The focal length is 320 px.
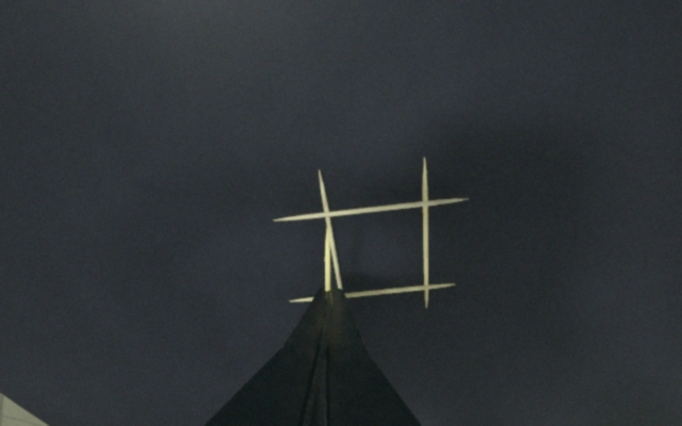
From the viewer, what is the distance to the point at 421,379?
148mm

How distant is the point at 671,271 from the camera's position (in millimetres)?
114

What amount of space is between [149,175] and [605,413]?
229 millimetres

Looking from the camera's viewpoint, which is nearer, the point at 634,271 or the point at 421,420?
the point at 634,271

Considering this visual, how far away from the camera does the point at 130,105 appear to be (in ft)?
0.293

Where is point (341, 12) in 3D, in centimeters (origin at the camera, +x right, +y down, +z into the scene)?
(0.0, -4.8, 7.7)

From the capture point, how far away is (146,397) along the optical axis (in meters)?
0.161

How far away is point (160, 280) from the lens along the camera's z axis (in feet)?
0.398

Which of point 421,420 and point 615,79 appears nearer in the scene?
point 615,79

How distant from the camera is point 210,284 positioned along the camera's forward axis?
122 millimetres

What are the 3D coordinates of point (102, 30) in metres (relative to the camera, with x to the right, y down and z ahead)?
(-0.060, -0.046, 0.080)

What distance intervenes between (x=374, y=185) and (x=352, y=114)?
0.023 m

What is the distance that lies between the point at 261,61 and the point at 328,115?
22mm

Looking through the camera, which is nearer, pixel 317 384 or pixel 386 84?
pixel 317 384

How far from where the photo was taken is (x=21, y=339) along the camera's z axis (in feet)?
0.461

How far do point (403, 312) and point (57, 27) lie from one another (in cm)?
13.7

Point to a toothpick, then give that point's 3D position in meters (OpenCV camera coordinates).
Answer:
(327, 241), at (-0.004, 0.007, 0.085)

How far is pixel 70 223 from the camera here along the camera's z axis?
10.9cm
